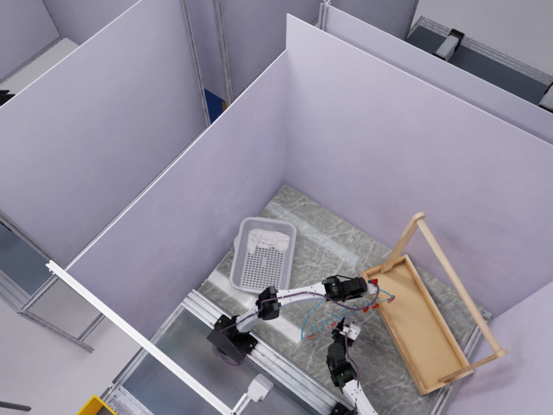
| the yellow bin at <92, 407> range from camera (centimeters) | 184 |
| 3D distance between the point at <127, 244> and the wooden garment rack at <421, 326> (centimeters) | 133 |
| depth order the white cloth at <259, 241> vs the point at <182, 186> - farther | white cloth at <259, 241> |
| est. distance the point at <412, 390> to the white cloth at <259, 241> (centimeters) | 93 |
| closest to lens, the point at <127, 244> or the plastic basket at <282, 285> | point at <127, 244> |
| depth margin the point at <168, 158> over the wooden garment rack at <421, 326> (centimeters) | 37 |
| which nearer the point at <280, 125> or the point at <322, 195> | point at <280, 125> |
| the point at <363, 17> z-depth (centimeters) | 207 |
